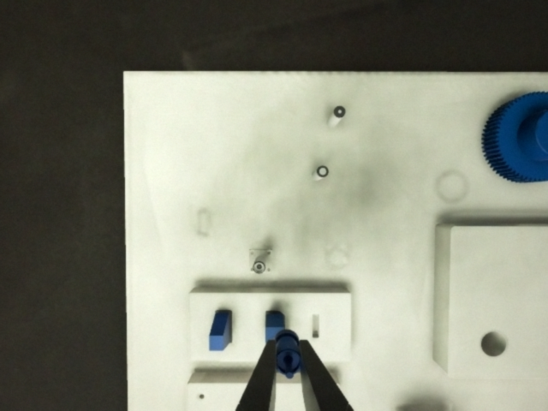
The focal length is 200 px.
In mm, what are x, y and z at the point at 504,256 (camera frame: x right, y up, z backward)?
(158, -35, -139)

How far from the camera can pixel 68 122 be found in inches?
6.16

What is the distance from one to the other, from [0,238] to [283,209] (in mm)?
222

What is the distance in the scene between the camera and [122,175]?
0.157m

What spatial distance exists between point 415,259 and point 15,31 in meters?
0.350

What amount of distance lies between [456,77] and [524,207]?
0.109 metres

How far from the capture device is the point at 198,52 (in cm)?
15.5

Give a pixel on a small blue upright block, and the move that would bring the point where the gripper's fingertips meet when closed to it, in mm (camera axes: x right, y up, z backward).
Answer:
(218,334), offset (-41, -8, -23)

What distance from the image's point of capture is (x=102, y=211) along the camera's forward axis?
15.8 cm

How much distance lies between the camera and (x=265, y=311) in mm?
145

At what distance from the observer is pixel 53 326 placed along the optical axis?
0.524 ft

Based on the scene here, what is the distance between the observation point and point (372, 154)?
0.151m

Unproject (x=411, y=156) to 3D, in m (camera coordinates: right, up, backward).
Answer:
(0.102, 0.037, -0.151)

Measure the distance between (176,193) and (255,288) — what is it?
92mm

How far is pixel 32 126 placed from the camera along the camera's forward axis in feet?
0.514
